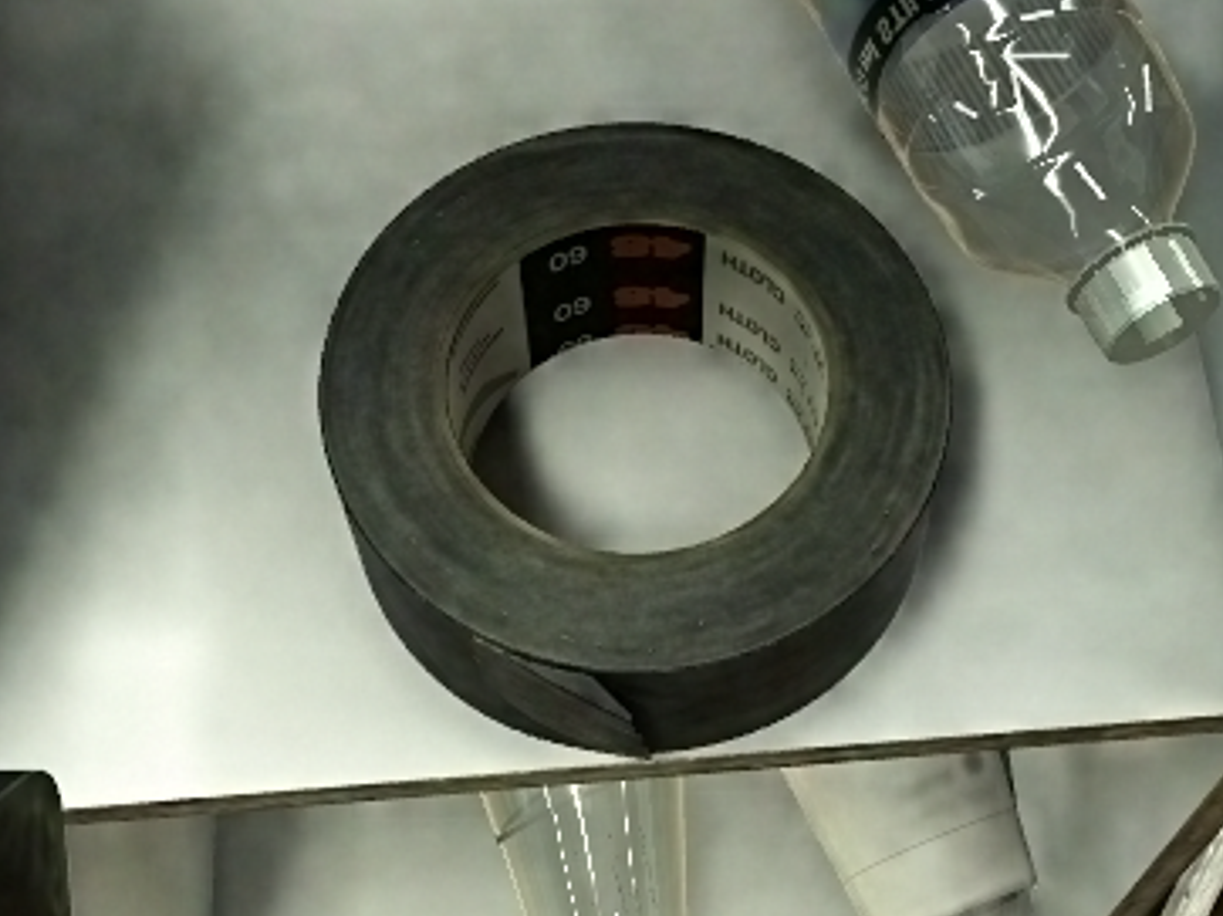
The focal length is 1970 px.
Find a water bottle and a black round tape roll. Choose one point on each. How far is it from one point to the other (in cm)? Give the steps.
Water bottle: pixel (1025, 170), depth ≈ 42.3 cm
Black round tape roll: pixel (481, 258), depth ≈ 40.7 cm
Difference in the image plane ≈ 11.5 cm
Depth difference = 42.3 - 40.7 = 1.6 cm
Distance = √(difference in the image plane² + depth difference²) = √(11.5² + 1.6²) = 11.6 cm
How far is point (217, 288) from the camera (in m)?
0.454
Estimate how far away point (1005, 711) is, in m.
0.424
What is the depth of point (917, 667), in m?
0.427
